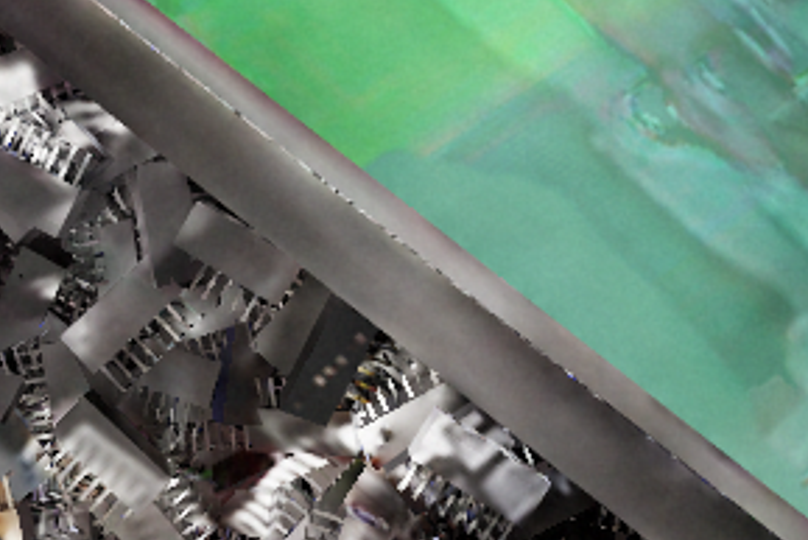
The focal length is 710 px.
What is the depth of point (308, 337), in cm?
12.0
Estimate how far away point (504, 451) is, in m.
0.114
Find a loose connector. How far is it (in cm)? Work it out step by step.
Position in the image: (490, 479)
Edges: (411, 444), (528, 517)
Size in the image = sqrt((528 - 411)^2 + (517 - 444)^2) = 138 px
Real size ≈ 2.1 cm
Depth = focal length * real size / size in the image = 710 * 2.1 / 138 = 10.8 cm
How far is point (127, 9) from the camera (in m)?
0.045
